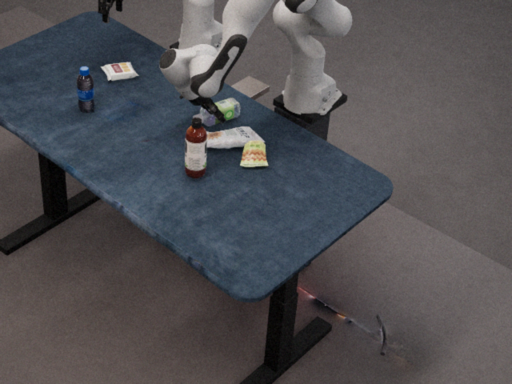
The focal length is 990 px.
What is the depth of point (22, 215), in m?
4.029
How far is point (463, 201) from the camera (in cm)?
427.5
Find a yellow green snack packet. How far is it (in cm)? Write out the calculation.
Position in the image: (256, 155)
Edge pixels: (252, 140), (254, 166)
Size in pixels = sqrt((254 - 252)^2 + (166 - 140)^2) = 26 px
Physical size ≈ 8.5 cm
Distance = focal length * physical size / size in pixels = 990 * 8.5 / 26 = 323.7 cm
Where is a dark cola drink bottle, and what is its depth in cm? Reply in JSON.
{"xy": [88, 82], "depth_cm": 324.8}
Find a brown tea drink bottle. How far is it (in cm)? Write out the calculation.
Position in the image: (194, 160)
Edge pixels: (185, 152), (206, 152)
Size in pixels = 206 - 185 = 21 px
Physical size ≈ 6.5 cm
Distance = focal length * physical size / size in pixels = 990 * 6.5 / 21 = 306.4 cm
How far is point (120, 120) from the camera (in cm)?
330.6
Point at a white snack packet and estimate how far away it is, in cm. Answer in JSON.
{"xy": [110, 70], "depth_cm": 349.0}
